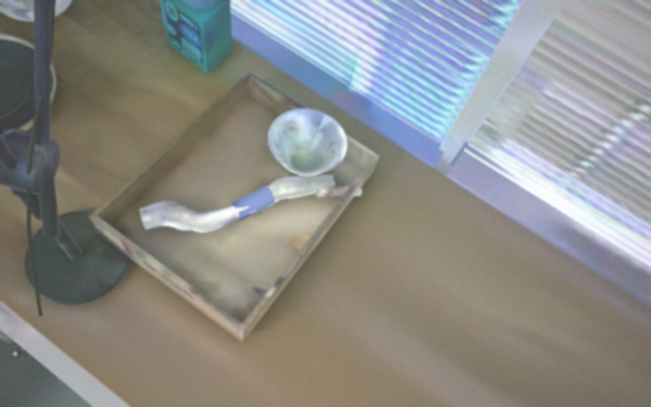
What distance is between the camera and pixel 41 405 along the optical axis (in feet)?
5.21

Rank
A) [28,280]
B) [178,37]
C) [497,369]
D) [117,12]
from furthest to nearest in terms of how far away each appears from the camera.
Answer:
[117,12] > [178,37] > [497,369] > [28,280]

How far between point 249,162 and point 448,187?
14.62 inches

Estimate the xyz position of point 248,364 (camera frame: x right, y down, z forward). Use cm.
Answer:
(-11.6, 24.2, 78.2)

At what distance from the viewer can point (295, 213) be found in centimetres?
89.3

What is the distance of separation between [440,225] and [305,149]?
0.28m

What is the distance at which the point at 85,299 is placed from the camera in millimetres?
776

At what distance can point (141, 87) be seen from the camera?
0.98m

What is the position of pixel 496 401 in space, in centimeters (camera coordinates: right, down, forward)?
(26.6, 30.8, 80.9)

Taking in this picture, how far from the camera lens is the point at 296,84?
103.7 cm

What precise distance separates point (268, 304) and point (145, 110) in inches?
17.45

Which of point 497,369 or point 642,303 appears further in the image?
point 642,303

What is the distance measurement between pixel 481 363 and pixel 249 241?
42.2cm

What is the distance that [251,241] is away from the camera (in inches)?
33.61

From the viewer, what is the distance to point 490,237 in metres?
0.94

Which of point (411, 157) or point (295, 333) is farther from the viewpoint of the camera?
point (411, 157)

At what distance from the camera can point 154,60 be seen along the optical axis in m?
1.01
